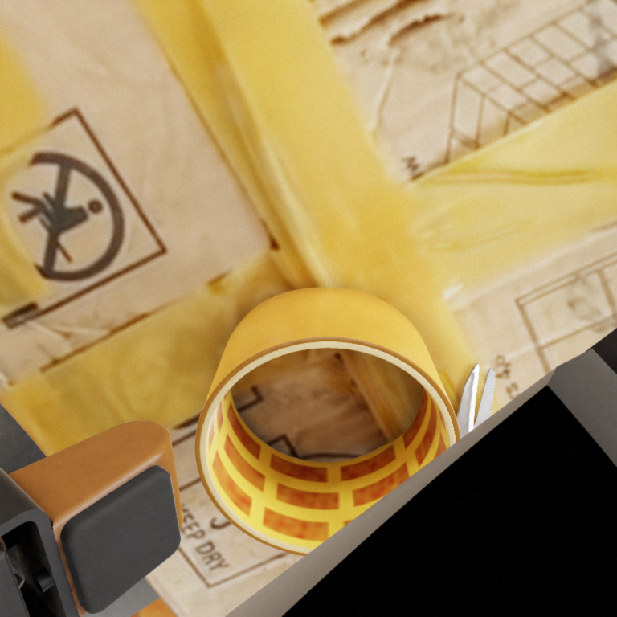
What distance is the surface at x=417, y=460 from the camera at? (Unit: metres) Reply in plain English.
0.193 m or so.
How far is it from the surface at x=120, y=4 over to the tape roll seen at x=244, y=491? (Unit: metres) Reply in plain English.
Just about 0.161 m.
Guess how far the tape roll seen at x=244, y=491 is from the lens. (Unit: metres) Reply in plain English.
I'd estimate 0.188 m.
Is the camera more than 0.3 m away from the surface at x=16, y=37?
no
